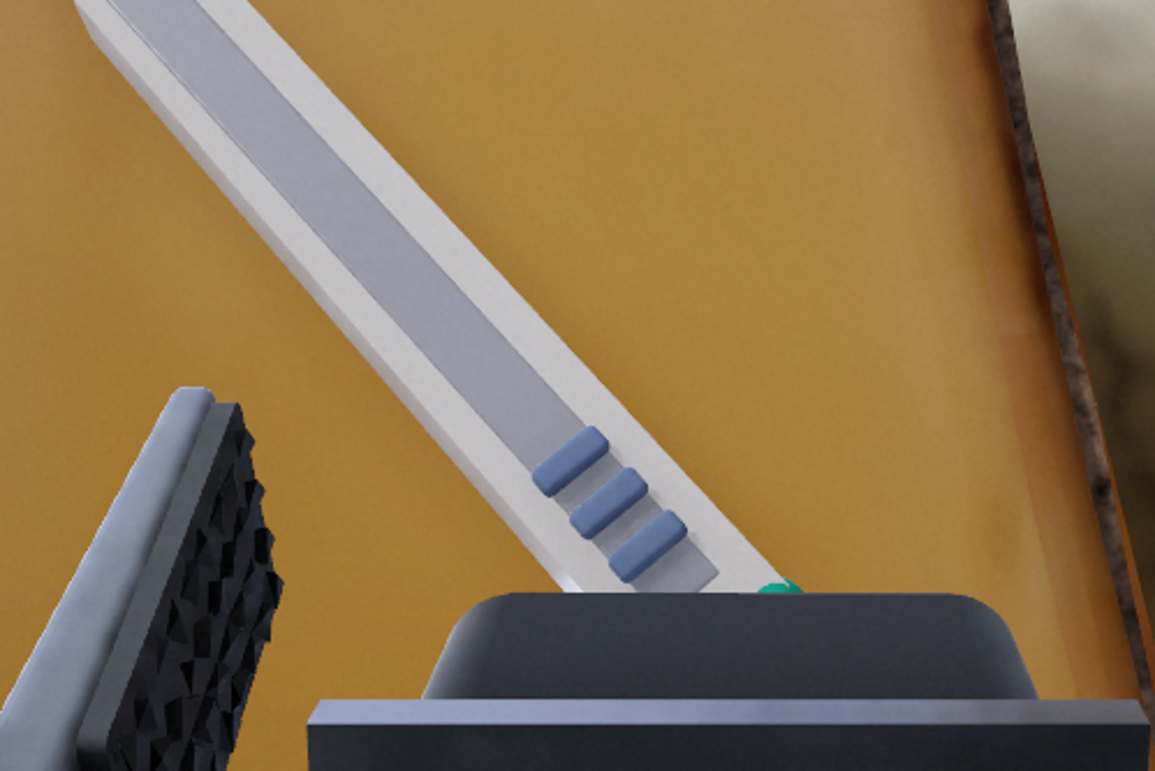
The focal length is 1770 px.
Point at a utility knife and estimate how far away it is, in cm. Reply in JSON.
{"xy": [410, 318], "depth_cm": 21.7}
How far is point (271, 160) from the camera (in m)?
0.224
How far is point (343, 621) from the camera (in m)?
0.214
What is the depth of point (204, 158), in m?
0.228
